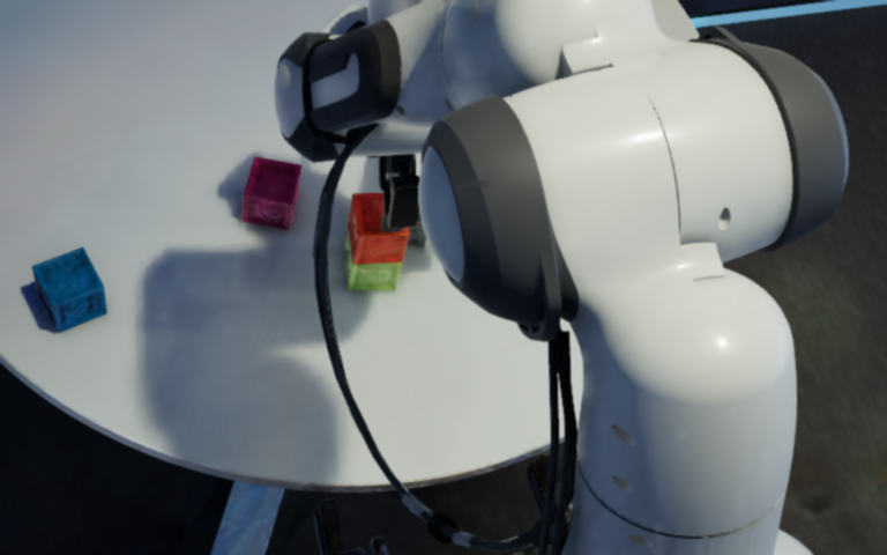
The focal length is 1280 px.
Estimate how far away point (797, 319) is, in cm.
239.2
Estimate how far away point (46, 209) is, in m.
1.382
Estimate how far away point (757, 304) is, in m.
0.601
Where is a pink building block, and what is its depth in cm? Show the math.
Pixel: (269, 185)
Edge pixels: (265, 226), (277, 160)
Apparent size = sqrt((277 - 265)^2 + (226 - 160)^2) = 67 px
Physical size ≈ 7.4 cm
Depth = focal length * physical size / apparent size = 1280 * 7.4 / 67 = 141.4 cm
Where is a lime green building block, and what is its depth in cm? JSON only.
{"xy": [379, 272], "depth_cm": 137.0}
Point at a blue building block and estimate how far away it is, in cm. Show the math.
Pixel: (83, 298)
Edge pixels: (56, 256), (84, 323)
Apparent size = sqrt((84 - 56)^2 + (323 - 256)^2) = 73 px
Physical size ≈ 7.5 cm
Depth = focal length * physical size / apparent size = 1280 * 7.5 / 73 = 131.5 cm
